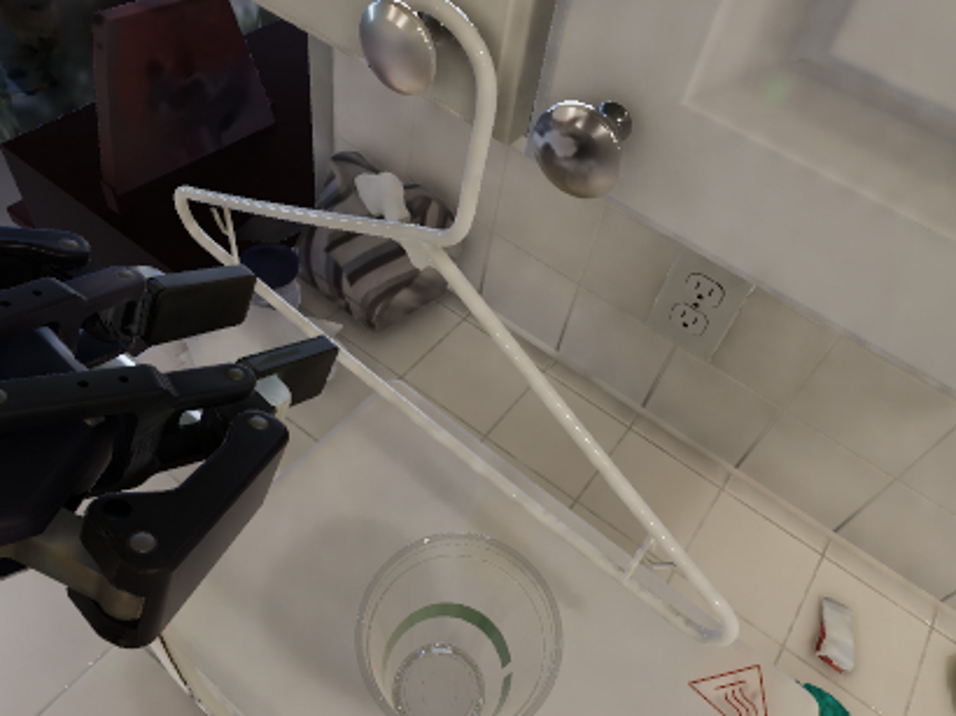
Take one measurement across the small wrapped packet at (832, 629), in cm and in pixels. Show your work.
Actual span ~ 6.7 cm
Edges: (829, 597), (836, 671)
Apparent span = sqrt((836 - 829)**2 + (671 - 597)**2) = 74 px
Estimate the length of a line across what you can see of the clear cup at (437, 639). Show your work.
Actual span ~ 9.3 cm
Edges: (354, 639), (561, 639)
Apparent span = 561 - 354 = 207 px
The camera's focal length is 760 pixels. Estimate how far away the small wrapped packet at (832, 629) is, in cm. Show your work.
Depth = focal length * actual span / apparent span = 760 * 6.7 / 74 = 68.8 cm
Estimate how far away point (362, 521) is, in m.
0.48
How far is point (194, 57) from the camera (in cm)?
114.0
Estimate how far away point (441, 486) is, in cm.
50.4
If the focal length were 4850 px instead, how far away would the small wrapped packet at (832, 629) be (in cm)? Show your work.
Depth = focal length * actual span / apparent span = 4850 * 6.7 / 74 = 439.1 cm
